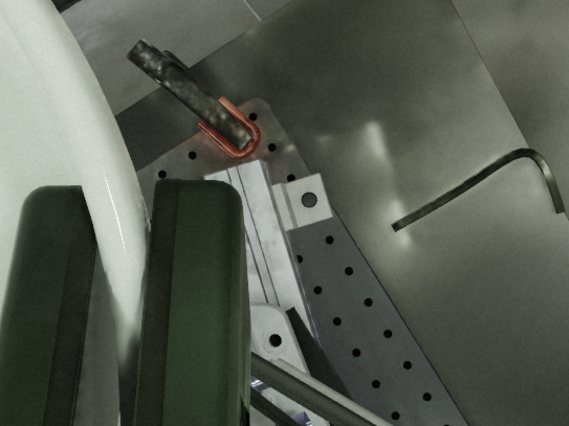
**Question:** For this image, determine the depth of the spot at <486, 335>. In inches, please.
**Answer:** 33.5 inches

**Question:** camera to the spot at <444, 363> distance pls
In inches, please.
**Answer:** 33.6 inches

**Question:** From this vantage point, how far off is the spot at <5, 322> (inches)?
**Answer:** 3.3 inches

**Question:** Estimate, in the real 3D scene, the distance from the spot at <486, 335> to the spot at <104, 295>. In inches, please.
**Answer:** 30.6 inches

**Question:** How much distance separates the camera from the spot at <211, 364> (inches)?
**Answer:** 3.2 inches

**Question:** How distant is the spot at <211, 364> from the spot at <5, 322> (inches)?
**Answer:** 0.6 inches

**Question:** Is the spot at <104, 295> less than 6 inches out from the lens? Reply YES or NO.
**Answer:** YES

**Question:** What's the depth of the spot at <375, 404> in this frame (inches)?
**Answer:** 33.3 inches

